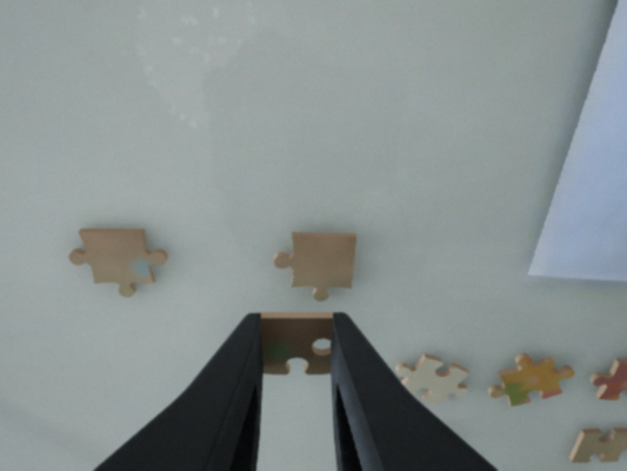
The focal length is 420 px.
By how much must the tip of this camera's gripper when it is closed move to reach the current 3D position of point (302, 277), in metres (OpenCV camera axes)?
(0.001, -0.010, 0.024)

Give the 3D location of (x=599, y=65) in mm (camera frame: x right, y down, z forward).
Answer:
(61, -36, 92)

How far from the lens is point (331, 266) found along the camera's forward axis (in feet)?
0.386

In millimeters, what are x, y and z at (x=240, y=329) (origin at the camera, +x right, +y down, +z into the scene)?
(-14, 18, 81)

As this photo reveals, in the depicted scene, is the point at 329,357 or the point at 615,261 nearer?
the point at 329,357

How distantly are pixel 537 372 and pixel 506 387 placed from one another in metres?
0.011

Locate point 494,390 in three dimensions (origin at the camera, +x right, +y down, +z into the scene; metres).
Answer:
(0.061, 0.052, 0.145)

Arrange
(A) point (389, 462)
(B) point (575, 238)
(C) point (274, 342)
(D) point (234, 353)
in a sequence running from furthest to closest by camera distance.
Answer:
(B) point (575, 238)
(C) point (274, 342)
(D) point (234, 353)
(A) point (389, 462)

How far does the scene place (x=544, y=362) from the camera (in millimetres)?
139

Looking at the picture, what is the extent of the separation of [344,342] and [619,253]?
0.087m

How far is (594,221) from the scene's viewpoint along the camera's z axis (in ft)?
0.364

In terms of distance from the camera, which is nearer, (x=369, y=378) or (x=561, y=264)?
(x=369, y=378)

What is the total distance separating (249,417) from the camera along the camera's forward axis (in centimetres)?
8.1

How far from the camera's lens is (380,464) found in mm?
46

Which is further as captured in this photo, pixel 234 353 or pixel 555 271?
pixel 555 271

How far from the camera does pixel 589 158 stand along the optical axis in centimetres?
10.2

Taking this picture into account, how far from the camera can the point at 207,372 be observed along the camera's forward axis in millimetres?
64

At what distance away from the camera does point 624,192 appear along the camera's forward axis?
10.6 centimetres

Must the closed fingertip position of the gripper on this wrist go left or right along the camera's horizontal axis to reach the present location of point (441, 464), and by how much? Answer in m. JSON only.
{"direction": "right", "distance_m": 0.018}

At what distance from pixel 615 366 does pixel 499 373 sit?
37 mm

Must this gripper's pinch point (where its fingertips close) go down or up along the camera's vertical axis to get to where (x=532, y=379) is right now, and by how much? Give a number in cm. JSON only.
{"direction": "down", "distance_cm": 2.6}

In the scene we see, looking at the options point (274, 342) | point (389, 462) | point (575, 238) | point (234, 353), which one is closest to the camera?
point (389, 462)

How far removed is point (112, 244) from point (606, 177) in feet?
0.416

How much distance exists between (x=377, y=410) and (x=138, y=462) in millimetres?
29

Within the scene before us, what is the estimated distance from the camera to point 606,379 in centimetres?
14.2

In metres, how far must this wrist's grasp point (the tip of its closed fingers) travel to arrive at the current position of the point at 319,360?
0.009
